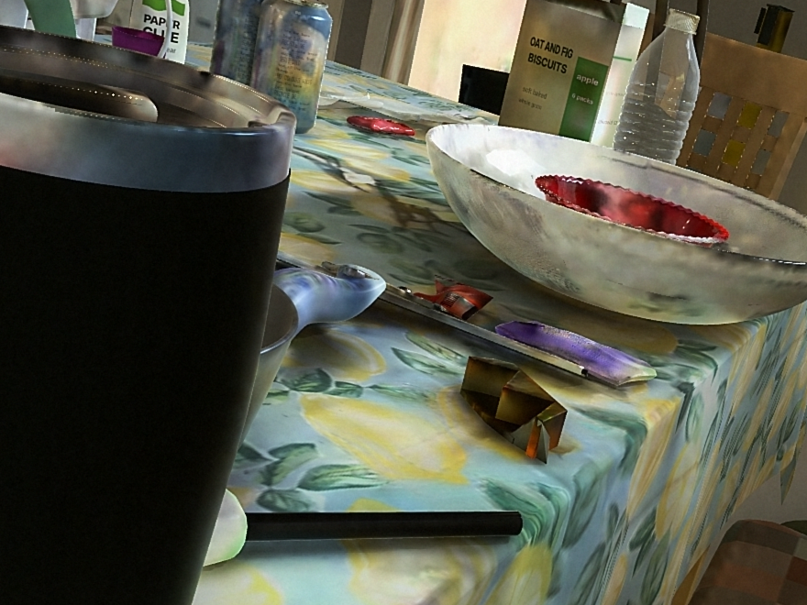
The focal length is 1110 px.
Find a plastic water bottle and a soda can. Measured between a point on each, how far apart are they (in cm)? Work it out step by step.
Plastic water bottle: at (673, 54), depth ≈ 96.3 cm
Soda can: at (303, 27), depth ≈ 102.3 cm
Offset across the image ≈ 33.9 cm
Depth offset = 102.3 − 96.3 = 6.0 cm
Distance = √(offset across the image² + depth offset²) = √(33.9² + 6.0²) = 34.4 cm
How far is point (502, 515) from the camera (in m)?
0.437
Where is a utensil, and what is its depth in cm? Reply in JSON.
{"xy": [328, 289], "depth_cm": 57.4}
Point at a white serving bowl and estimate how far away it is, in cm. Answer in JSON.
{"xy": [466, 169], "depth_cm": 71.9}
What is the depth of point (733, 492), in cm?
110.8
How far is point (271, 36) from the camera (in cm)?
102.6
